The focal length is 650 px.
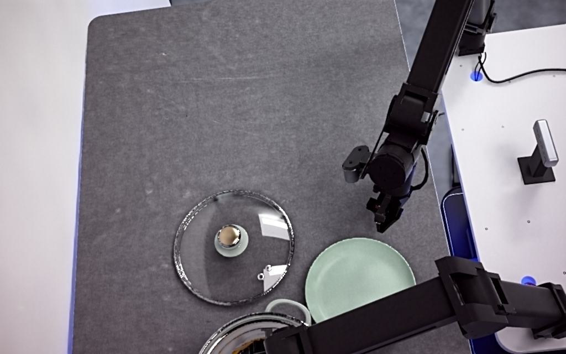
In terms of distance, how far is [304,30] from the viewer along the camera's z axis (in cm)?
149.5

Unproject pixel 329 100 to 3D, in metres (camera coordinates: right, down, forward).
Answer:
(0.100, -0.164, 1.403)

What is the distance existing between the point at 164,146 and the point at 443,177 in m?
1.061

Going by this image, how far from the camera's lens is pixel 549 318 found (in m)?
0.967

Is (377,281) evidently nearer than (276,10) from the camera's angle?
Yes

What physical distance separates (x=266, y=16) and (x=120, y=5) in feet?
1.896

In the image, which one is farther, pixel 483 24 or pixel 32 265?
pixel 483 24

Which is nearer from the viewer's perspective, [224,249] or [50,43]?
[224,249]

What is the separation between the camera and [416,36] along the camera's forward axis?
238.3cm

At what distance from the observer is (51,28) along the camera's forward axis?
53.71 inches

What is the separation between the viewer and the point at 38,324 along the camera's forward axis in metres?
1.146

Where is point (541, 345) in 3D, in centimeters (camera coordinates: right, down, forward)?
(44.8, 29.1, 113.2)

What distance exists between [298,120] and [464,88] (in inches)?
14.04

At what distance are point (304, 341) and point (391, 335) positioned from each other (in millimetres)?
111

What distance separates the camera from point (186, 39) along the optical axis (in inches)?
59.96

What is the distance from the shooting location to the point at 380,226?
1.184 m

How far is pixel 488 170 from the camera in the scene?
50.82 inches
